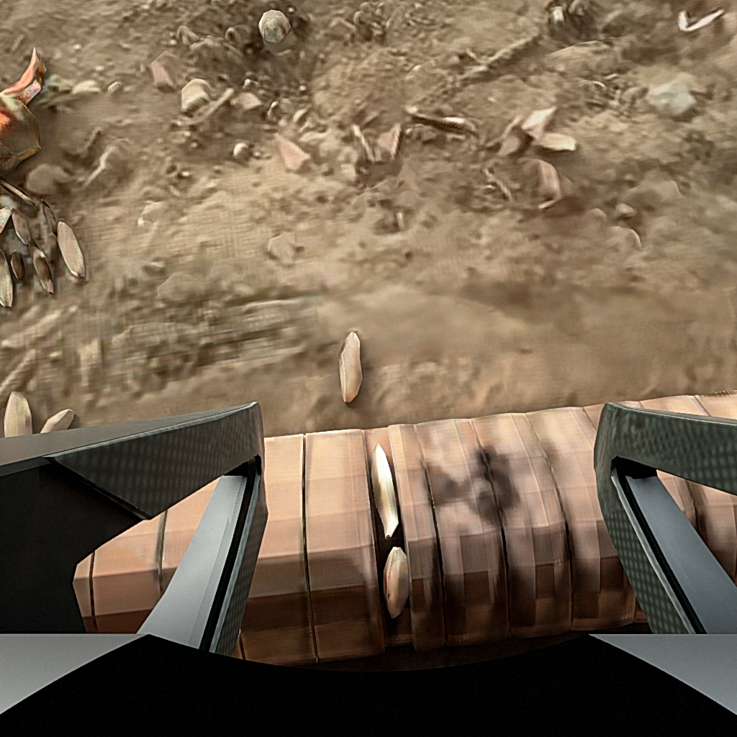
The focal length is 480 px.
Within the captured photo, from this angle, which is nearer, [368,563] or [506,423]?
[368,563]

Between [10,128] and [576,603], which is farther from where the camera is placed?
[10,128]

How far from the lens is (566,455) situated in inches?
6.21

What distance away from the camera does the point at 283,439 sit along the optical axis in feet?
0.550

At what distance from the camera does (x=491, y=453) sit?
0.162 m

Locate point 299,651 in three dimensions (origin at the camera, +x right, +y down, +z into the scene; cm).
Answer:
(-2.1, 8.6, 14.6)

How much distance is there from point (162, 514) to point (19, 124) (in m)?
0.174

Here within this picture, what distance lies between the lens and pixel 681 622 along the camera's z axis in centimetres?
6.9

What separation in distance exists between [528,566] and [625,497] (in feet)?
0.234

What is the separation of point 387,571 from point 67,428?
128 millimetres

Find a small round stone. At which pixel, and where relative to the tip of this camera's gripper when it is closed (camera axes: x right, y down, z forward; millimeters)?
(278, 28), offset (-52, -166, 120)

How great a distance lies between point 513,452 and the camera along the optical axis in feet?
0.519

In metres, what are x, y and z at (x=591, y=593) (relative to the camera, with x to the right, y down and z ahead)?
(0.069, 0.069, 0.148)

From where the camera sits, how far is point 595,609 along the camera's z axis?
150mm

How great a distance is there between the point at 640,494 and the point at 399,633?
0.102 meters

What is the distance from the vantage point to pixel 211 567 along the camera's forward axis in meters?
0.075

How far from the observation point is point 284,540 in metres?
0.144

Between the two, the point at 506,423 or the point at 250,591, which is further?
the point at 506,423
